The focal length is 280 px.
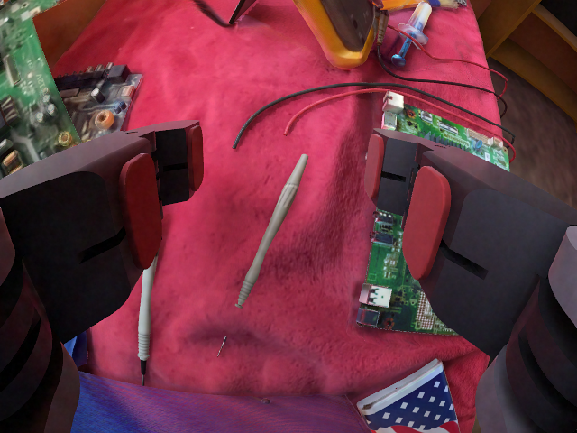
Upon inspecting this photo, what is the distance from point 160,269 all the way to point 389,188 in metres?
0.159

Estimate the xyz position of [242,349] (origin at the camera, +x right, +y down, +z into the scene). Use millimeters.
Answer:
(-32, 92, 175)

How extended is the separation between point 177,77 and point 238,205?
137 mm

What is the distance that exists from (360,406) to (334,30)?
0.943 ft

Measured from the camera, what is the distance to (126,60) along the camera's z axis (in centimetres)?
22.2

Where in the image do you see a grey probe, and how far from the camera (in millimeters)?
(280, 209), 190 millimeters

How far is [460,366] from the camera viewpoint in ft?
0.594

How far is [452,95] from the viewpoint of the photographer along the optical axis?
238 mm

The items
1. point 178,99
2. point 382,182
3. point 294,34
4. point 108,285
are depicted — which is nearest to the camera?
point 108,285

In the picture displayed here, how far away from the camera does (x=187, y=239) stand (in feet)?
0.623

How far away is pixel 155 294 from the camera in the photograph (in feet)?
0.577

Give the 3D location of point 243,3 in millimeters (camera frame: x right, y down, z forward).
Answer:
(-41, -195, 199)

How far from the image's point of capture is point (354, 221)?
0.202m

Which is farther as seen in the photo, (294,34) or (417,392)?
(294,34)

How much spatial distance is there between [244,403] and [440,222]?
0.537ft

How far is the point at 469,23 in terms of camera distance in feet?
0.897

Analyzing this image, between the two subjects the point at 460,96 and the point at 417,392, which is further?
the point at 460,96

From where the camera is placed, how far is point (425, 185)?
0.261ft
